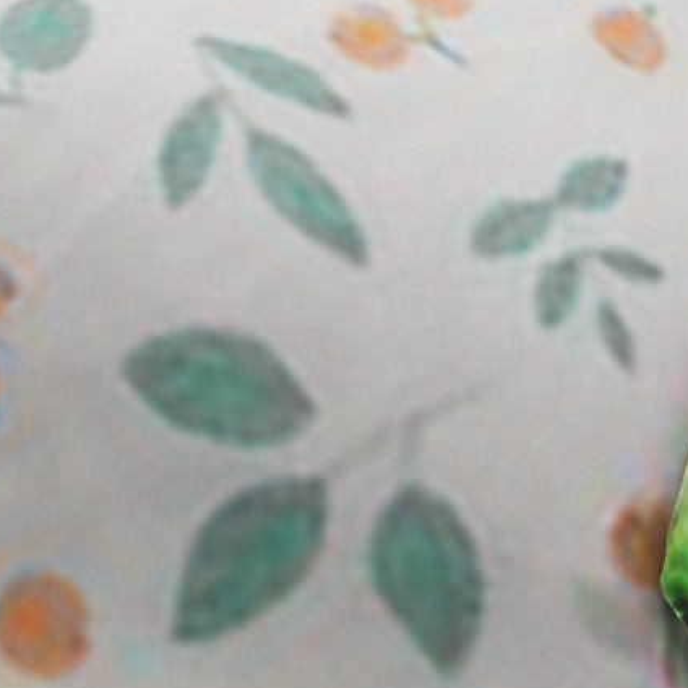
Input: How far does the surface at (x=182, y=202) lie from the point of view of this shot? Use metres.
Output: 0.220
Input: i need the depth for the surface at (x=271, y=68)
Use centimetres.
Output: 23.5
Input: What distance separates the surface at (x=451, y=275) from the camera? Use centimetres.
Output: 22.1
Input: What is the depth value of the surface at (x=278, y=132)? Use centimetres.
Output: 22.9
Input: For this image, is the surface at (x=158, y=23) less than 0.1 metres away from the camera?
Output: no
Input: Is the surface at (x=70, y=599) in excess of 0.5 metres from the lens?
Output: no
